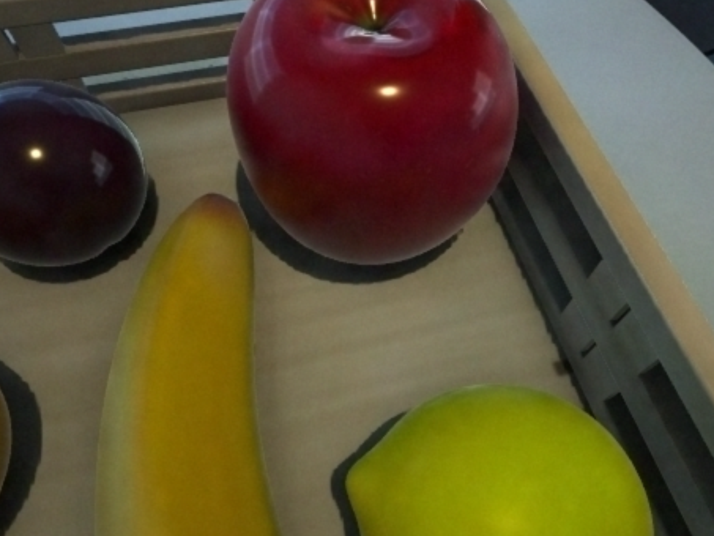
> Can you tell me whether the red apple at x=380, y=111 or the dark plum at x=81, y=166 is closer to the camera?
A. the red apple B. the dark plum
A
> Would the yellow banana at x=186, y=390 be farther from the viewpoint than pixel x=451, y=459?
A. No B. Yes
B
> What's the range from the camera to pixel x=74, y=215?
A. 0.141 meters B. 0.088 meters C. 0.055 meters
A
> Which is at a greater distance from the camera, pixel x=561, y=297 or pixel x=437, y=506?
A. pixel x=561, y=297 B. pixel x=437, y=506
A
